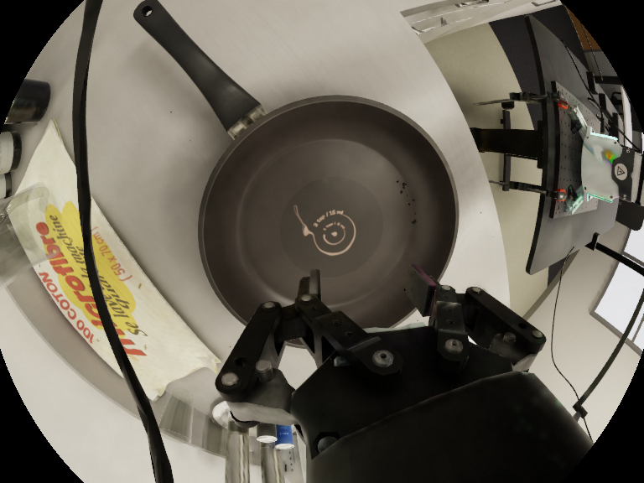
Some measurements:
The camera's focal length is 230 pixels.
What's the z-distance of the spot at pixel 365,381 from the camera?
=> Around 6.5 centimeters
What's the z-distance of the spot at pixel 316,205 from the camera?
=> Around 28.4 centimeters
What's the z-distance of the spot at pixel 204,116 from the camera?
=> Around 22.4 centimeters
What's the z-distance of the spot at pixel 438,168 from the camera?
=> Around 24.8 centimeters
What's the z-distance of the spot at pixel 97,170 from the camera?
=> Around 20.9 centimeters
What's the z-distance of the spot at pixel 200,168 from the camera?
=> Around 24.6 centimeters
